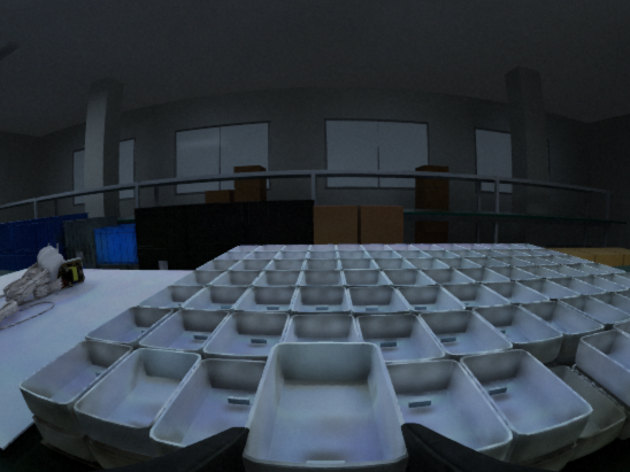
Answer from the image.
How far is the white container at 627,360 from me, looking through this camera?
1: 18 cm
2: 11 cm
2
From the wrist camera, does the white container at 627,360 show up left or right of the gripper?
1: right
2: left
1
